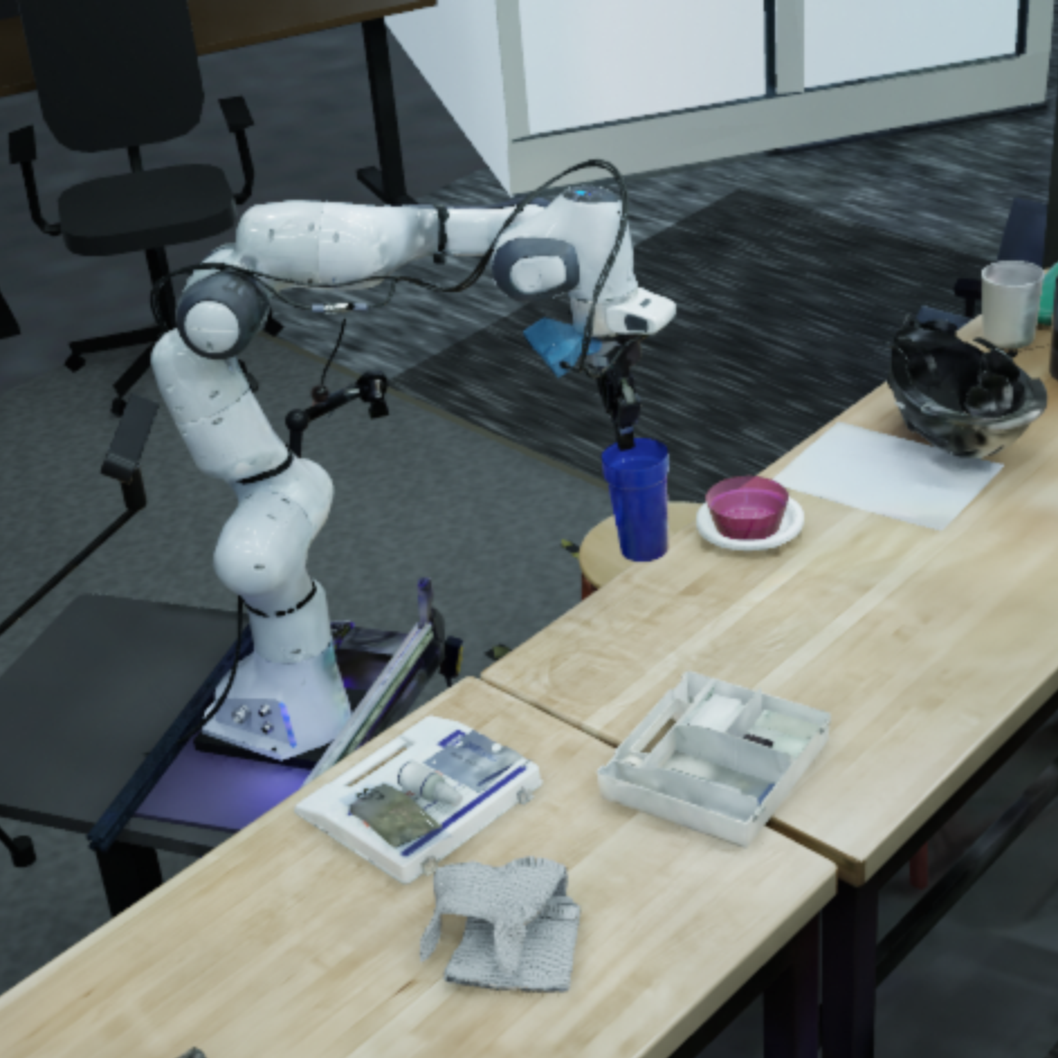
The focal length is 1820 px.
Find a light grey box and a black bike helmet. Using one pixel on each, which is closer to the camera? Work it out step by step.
Light grey box: pixel (771, 780), depth: about 217.2 cm
Black bike helmet: pixel (989, 391), depth: about 266.0 cm
Comparison: 217.2 < 266.0
Closer: light grey box
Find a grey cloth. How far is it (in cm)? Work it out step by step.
Pixel: (502, 908)
Opposite edges: (433, 912), (576, 932)
Apparent span = sqrt((576 - 433)^2 + (932 - 912)^2) = 144 px
Real span: about 15.6 cm
Depth = focal length * real span / apparent span = 1820 * 15.6 / 144 = 197.2 cm
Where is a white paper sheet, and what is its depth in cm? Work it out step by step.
Pixel: (823, 468)
Opposite edges: (802, 453), (974, 498)
Apparent span = sqrt((974 - 802)^2 + (498 - 453)^2) = 178 px
Real span: about 28.0 cm
Depth = focal length * real span / apparent span = 1820 * 28.0 / 178 = 286.3 cm
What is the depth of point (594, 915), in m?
2.011
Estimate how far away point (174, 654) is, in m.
2.898
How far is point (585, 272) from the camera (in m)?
2.274
